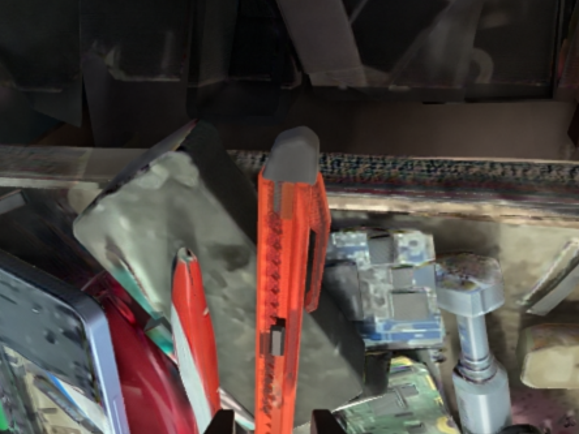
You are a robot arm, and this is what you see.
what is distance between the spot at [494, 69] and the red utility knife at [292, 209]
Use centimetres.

57 cm.

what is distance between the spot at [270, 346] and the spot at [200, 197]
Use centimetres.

5 cm.

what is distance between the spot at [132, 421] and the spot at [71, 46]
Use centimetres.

43 cm.

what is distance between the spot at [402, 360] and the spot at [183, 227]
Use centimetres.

9 cm.

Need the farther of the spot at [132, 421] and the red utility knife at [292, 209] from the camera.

The spot at [132, 421].

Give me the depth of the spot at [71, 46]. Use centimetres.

51 cm.

